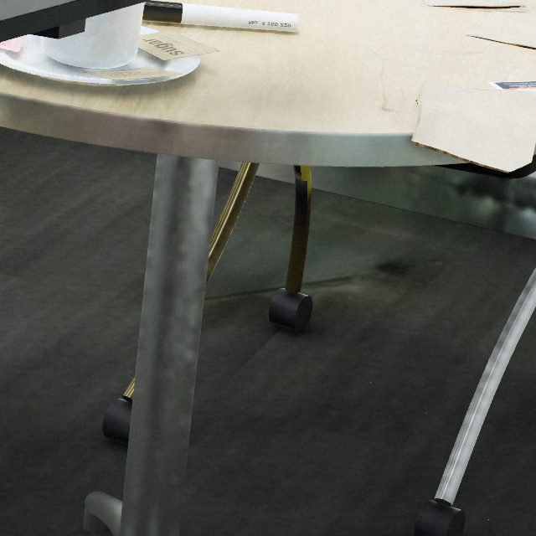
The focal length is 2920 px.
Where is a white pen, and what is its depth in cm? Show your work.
Pixel: (251, 18)
Opposite edges: (182, 13), (298, 21)
Apparent span = sqrt((298 - 182)^2 + (21 - 13)^2) = 116 px
Physical span ≈ 10.4 cm
Distance = focal length * physical span / apparent span = 2920 * 10.4 / 116 = 261.8 cm
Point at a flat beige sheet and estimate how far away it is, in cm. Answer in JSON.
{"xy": [471, 135], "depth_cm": 240.2}
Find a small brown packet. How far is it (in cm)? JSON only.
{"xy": [146, 71], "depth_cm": 240.0}
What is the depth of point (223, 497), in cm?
340.1
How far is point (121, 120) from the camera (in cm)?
233.4
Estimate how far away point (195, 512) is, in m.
3.353
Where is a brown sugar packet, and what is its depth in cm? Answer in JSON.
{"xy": [175, 42], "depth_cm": 249.3}
